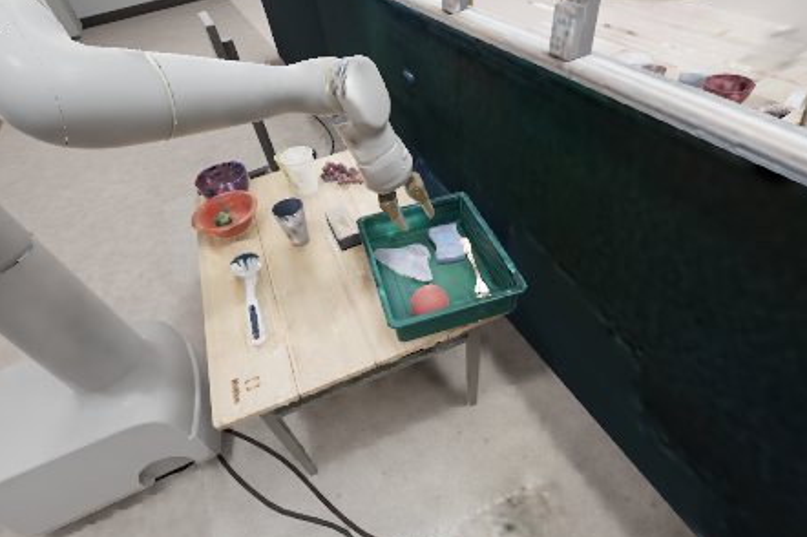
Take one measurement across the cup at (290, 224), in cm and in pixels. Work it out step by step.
Actual span ≈ 11.3 cm
Edge pixels: (285, 199), (295, 246)
Span in pixels = sqrt((295 - 285)^2 + (246 - 199)^2) = 48 px
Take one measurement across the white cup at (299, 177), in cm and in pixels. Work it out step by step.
Actual span ≈ 12.8 cm
Edge pixels: (294, 148), (303, 195)
Span in pixels = sqrt((303 - 294)^2 + (195 - 148)^2) = 48 px
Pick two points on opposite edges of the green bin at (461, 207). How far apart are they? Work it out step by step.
Actual span ≈ 26.5 cm
Edge pixels: (374, 282), (501, 244)
Span in pixels = sqrt((501 - 374)^2 + (282 - 244)^2) = 133 px
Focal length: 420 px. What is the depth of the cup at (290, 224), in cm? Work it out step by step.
Distance from the camera = focal length * actual span / span in pixels = 420 * 11.3 / 48 = 98.9 cm
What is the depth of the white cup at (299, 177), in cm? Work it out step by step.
Distance from the camera = focal length * actual span / span in pixels = 420 * 12.8 / 48 = 112.0 cm
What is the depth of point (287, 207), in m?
1.005
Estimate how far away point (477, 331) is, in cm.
92.3
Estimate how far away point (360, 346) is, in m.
0.812
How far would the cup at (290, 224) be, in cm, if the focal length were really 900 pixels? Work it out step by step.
Distance from the camera = focal length * actual span / span in pixels = 900 * 11.3 / 48 = 211.9 cm
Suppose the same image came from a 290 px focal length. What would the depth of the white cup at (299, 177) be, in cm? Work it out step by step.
Distance from the camera = focal length * actual span / span in pixels = 290 * 12.8 / 48 = 77.3 cm
